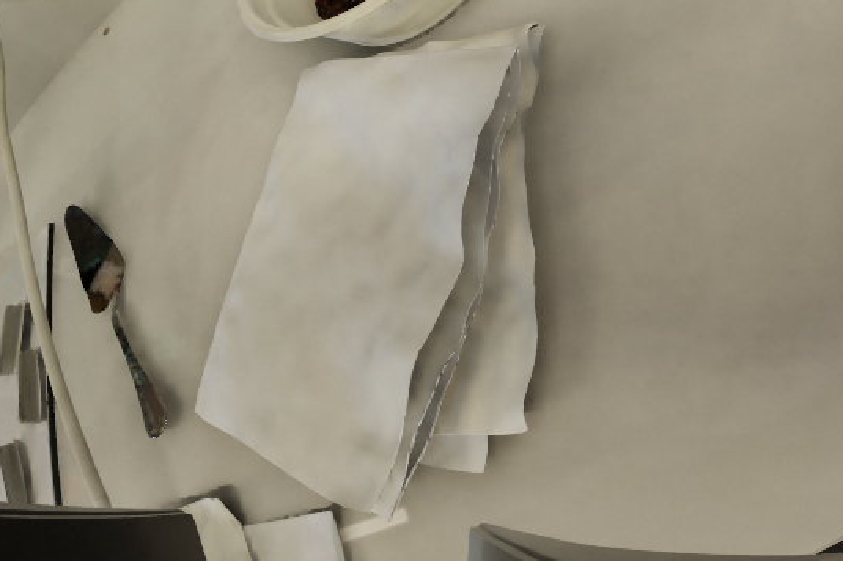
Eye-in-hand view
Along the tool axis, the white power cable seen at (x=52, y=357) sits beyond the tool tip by 19.1 cm.
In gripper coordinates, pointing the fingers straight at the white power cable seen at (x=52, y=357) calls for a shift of 18.3 cm to the left and 9.1 cm down.
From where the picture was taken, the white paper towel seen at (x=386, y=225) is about 24.3 cm away.
